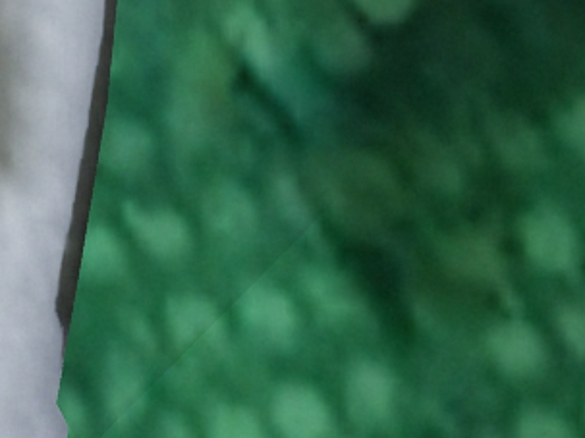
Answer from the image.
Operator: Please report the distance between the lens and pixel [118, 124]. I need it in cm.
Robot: 16.8 cm
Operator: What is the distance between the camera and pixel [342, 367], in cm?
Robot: 15.9 cm
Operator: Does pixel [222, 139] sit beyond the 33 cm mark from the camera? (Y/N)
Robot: N
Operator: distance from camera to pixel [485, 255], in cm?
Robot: 15.8 cm
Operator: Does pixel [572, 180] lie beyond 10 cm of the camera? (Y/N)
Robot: Y
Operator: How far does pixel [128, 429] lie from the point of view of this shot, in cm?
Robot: 16.2 cm
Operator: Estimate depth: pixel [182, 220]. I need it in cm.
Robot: 16.5 cm
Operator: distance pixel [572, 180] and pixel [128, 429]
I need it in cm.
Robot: 5.0 cm
